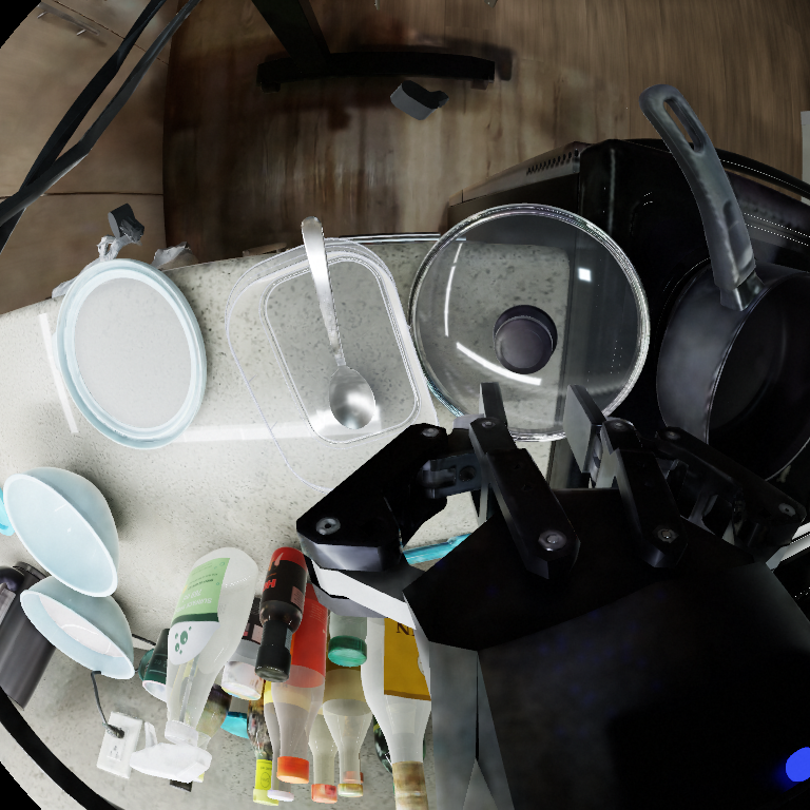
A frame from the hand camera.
(1) Looking at this frame, should the TCP go left to align with the dark saucepan at (773, 350)?
Solution: no
(2) Looking at this frame, should the TCP go left to align with the clear bottle at (231, 576)?
Solution: yes
(3) Looking at this frame, should the TCP go left to align with point (722, 396)?
Solution: no
(4) Looking at this frame, should the TCP go left to align with the round disc at (107, 329)?
Solution: yes
